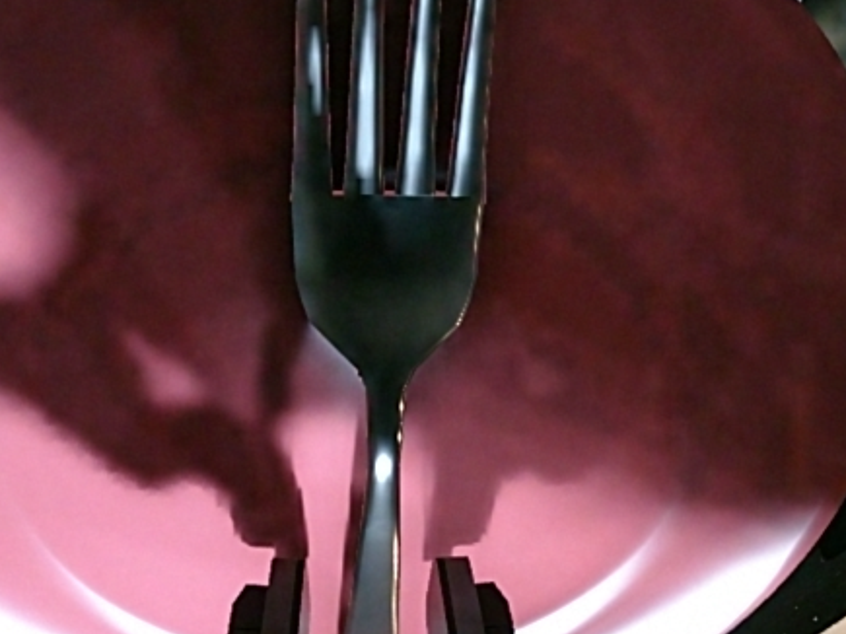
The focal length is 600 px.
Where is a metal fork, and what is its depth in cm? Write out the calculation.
Pixel: (347, 251)
Edge pixels: (301, 299), (468, 304)
Apparent size = √((468 − 301)² + (304 − 299)²) = 167 px
Physical size ≈ 2.3 cm
Distance from the camera = focal length × physical size / apparent size = 600 × 2.3 / 167 = 8.3 cm
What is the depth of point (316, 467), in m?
0.112
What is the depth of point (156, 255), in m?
0.086
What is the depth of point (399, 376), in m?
0.084
